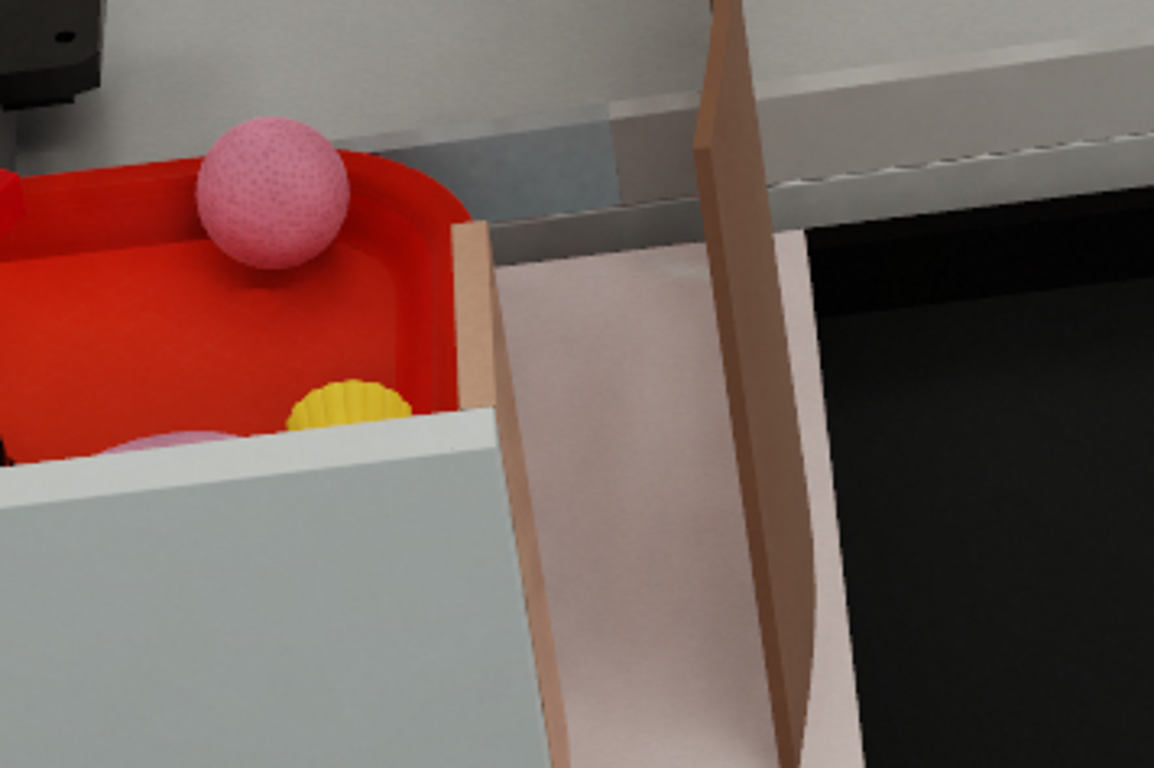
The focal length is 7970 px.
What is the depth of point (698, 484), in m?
2.040
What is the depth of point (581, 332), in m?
2.105
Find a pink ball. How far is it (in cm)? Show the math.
Pixel: (286, 215)
Opposite edges: (219, 139), (325, 246)
Apparent span = √((325 − 219)² + (246 − 139)²) = 151 px
True span ≈ 4.0 cm
Distance from the camera = focal length × true span ÷ apparent span = 7970 × 4.0 ÷ 151 = 211.1 cm
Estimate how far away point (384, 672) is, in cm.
183.2
